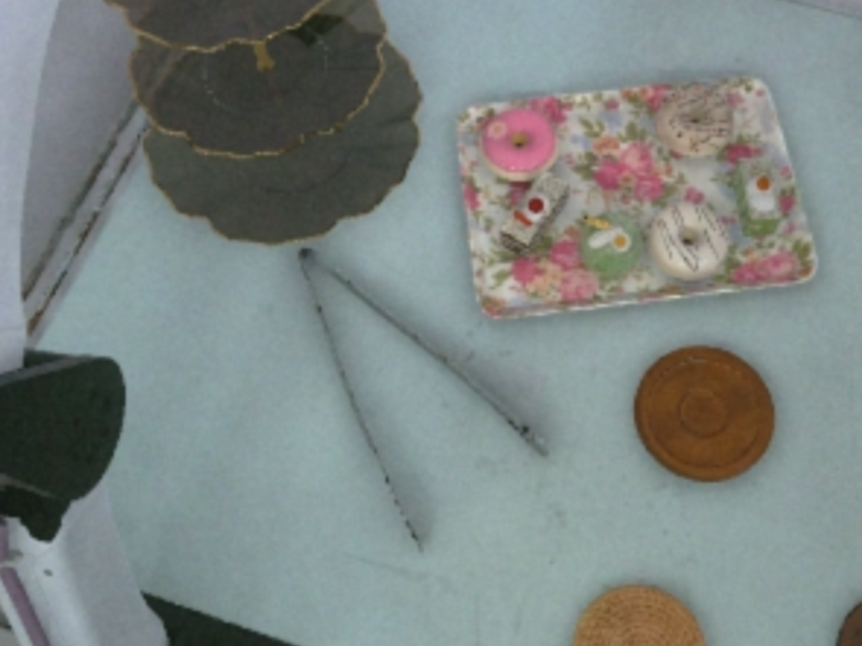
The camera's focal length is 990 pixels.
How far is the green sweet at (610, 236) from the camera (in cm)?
86.4
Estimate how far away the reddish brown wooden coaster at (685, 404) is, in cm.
81.2
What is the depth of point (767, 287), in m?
0.87
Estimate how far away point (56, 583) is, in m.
0.48
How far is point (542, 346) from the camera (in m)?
0.84
